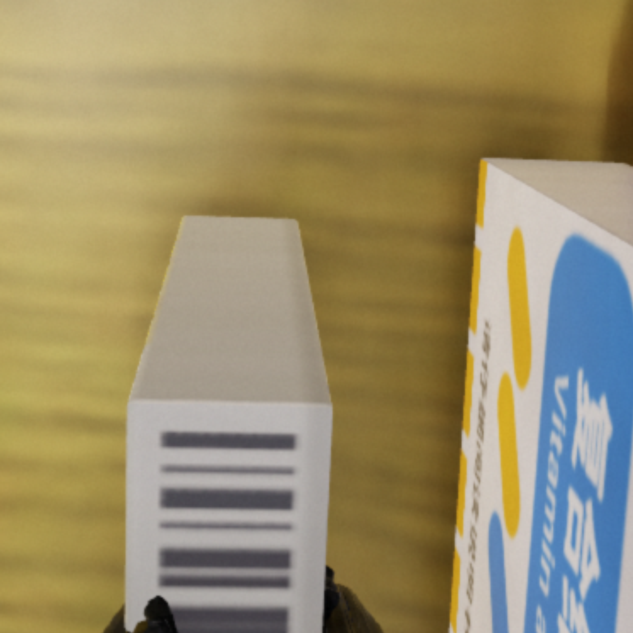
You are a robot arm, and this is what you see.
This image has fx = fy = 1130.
Input: Given point <537, 550> and point <467, 396>, return the one farther from the camera.
Output: point <467, 396>
Input: How much distance separates the camera from point <263, 352> (m)? Round it. Number only.
Output: 0.09
Input: In terms of distance to the camera, which is greater: point <167, 599> or point <299, 252>?
Output: point <299, 252>
Input: How much distance separates the camera from point <138, 499> (m)? Round it. Number only.
Output: 0.08
Input: What is the depth value of point <148, 442> (m)? Round it. Number only.
Output: 0.08
Input: Q: distance between point <467, 396> and point <167, 599> (m)? Round it. Number only.
Output: 0.09
